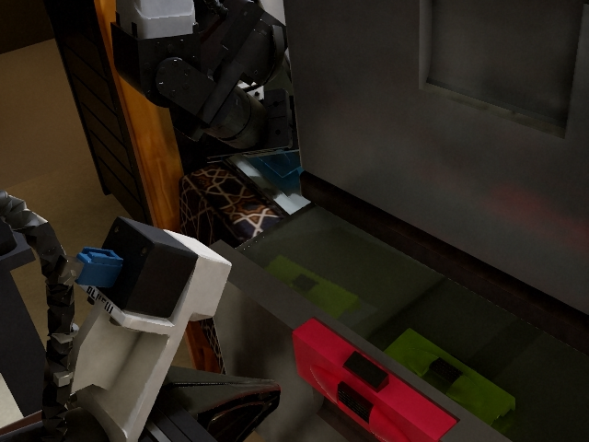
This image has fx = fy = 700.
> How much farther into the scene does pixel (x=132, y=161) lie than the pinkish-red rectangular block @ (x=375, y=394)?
About 964 millimeters
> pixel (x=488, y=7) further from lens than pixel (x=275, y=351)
Nope
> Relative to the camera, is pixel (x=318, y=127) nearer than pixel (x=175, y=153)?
Yep
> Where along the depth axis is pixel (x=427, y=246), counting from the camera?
About 407 millimeters
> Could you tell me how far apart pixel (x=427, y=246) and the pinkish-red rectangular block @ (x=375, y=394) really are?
About 101 millimeters
